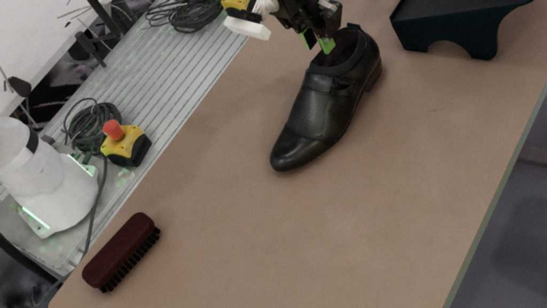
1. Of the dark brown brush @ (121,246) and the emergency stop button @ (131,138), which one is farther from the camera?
the emergency stop button
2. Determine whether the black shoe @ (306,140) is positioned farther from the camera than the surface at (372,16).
no
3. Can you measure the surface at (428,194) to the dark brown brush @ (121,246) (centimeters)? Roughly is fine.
48cm
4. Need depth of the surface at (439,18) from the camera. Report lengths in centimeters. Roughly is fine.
92cm
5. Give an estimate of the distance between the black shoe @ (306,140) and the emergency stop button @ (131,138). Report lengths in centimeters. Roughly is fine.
51cm
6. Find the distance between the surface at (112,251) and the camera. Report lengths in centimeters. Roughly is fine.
94cm
